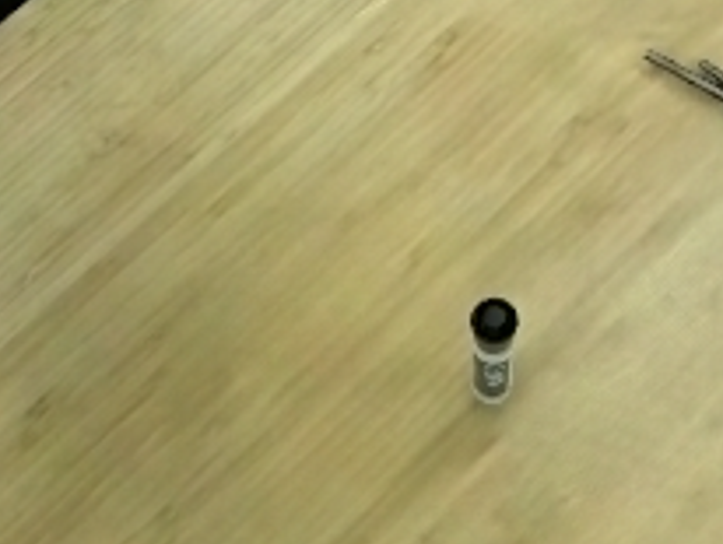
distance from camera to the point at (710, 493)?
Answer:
469 mm
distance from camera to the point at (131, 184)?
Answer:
556 mm
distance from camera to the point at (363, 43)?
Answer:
567 mm
